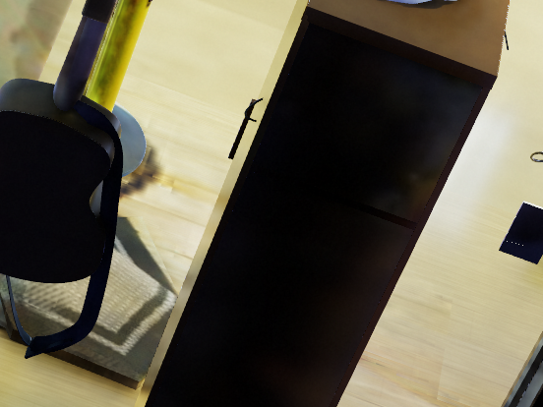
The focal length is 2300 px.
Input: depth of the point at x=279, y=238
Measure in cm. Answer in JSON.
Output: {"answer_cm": 444}
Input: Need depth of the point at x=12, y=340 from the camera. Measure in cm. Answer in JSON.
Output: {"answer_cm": 537}
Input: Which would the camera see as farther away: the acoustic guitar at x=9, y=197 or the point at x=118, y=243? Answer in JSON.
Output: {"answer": "point at x=118, y=243"}
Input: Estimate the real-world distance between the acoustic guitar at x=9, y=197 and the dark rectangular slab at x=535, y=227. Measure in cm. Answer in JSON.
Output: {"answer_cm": 105}
